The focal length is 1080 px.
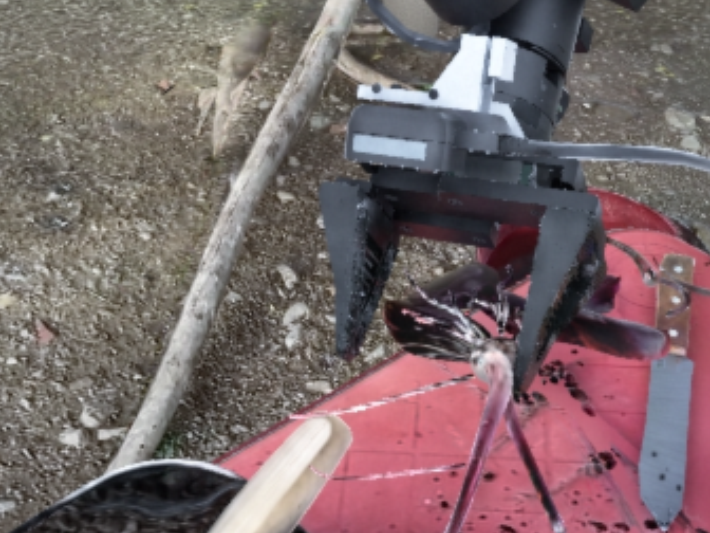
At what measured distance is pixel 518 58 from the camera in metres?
0.494

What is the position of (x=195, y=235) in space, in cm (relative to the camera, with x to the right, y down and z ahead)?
(-30.5, -5.8, 209.2)

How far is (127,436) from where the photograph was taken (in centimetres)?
162.1

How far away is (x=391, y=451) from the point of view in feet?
2.312

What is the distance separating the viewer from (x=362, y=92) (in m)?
0.435

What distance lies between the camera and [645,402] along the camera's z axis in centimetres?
73.3

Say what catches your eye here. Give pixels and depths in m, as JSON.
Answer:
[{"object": "long wooden stick", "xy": [318, 53], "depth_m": 1.965}, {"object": "trowel", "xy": [282, 498], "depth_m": 0.527}, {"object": "uprooted purple plant", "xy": [425, 326], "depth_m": 0.515}]

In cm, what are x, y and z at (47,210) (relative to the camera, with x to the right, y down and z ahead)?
(-61.7, -11.2, 221.1)

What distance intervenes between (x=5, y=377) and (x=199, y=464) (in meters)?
1.305

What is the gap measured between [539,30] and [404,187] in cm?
9.6

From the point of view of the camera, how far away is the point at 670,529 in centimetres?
64.7

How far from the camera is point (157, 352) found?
5.987 feet

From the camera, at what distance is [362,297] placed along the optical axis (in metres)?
0.515

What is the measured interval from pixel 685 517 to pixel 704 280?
0.797ft
